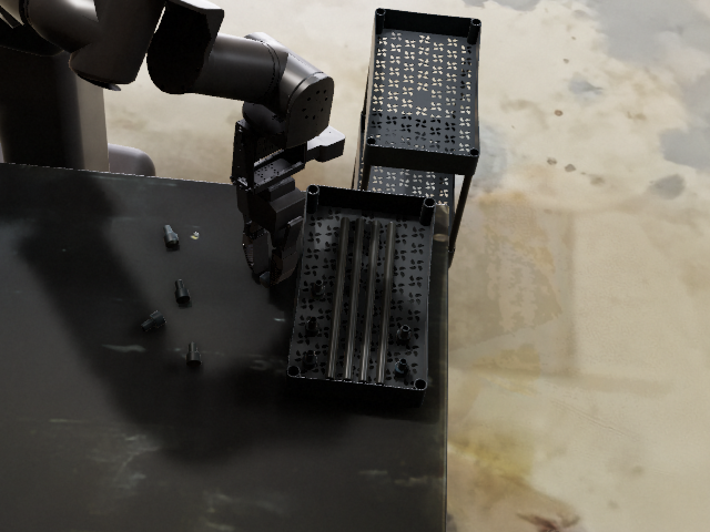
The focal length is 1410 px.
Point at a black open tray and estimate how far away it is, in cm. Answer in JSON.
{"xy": [316, 195], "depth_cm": 202.3}
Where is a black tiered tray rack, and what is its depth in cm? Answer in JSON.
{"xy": [385, 20], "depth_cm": 248.7}
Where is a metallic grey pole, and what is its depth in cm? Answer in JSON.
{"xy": [382, 338], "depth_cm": 193.8}
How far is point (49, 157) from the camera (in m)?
2.298
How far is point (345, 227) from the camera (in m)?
2.033
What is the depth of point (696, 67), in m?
3.356
